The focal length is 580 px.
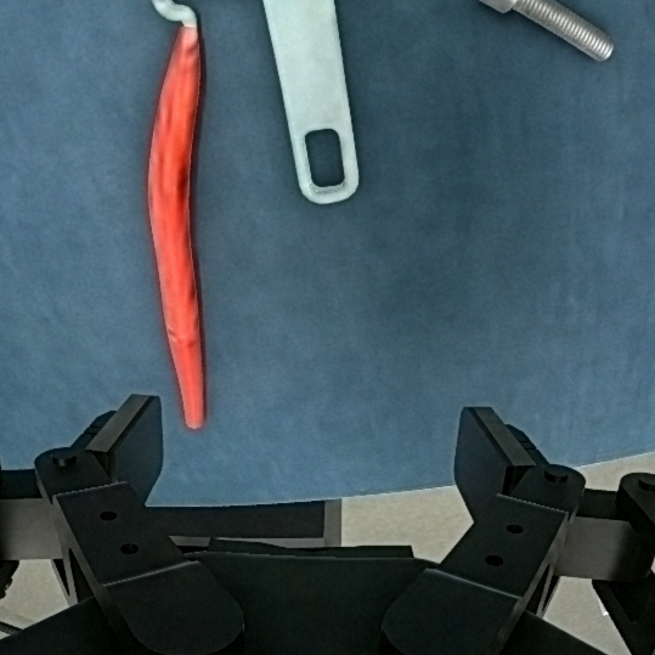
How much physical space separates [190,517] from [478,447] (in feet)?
0.83

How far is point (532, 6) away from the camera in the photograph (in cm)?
15.4

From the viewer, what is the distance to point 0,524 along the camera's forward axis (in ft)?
0.30

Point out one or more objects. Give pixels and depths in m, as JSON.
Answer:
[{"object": "small silver rod", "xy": [545, 11], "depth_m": 0.155}]

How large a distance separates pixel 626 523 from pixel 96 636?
0.297 feet

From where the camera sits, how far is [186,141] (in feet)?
0.60

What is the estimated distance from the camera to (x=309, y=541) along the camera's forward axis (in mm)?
322

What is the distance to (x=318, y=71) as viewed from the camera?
172 mm

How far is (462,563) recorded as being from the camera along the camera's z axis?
0.231 feet

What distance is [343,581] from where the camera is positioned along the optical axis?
7.5 cm

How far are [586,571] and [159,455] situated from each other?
0.10 metres

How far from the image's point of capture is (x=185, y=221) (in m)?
0.20

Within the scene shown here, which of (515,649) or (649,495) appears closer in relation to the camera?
(515,649)

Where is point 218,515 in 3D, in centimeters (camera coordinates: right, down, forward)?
(-6.5, 11.5, 33.8)

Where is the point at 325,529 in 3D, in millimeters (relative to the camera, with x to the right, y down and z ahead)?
(-1, 120, 332)

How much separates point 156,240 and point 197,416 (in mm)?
89
